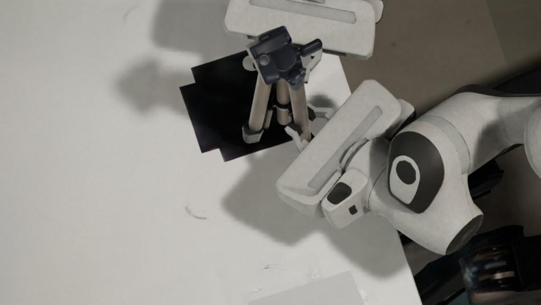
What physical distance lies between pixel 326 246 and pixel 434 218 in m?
0.320

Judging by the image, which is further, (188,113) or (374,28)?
(188,113)

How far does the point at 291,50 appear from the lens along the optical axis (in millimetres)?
2301

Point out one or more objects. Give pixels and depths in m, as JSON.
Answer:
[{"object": "tripod", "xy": [285, 60], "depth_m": 2.298}]

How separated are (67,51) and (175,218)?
0.299m

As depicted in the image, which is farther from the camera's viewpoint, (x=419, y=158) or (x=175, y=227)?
(x=175, y=227)

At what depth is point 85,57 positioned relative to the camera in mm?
2735

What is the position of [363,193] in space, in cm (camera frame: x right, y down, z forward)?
(12.1, 5.2, 242.4)

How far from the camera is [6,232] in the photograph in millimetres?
2669

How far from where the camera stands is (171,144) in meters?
2.697

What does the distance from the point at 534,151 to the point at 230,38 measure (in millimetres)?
699

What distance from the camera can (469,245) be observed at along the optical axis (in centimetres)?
289.4

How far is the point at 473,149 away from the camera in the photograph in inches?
92.35

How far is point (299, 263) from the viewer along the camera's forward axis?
8.682 feet

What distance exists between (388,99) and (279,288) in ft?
1.104

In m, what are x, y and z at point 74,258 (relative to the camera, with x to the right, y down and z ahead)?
(-0.278, 0.150, 2.656)

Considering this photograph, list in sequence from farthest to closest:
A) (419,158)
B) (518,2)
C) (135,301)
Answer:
(518,2), (135,301), (419,158)

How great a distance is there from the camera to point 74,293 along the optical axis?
2.643 metres
